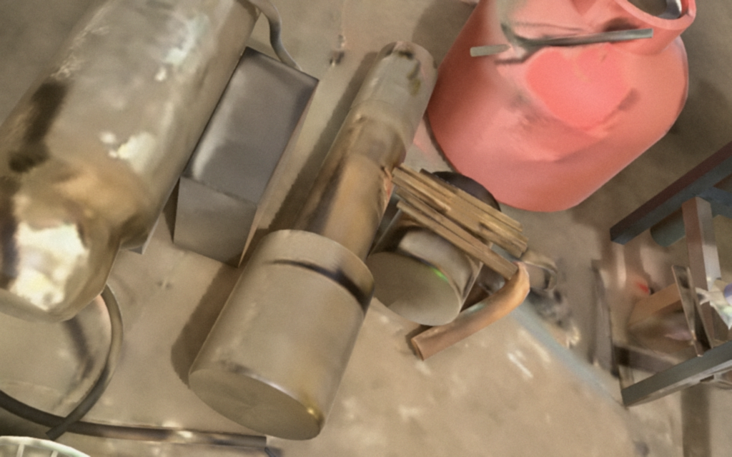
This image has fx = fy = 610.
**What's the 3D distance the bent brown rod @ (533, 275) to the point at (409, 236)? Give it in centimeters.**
23.5cm.

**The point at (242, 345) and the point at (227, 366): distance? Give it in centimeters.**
2.4cm.

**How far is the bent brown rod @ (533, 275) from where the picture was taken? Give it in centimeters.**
88.0cm.

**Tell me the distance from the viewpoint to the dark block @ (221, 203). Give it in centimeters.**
66.5cm.

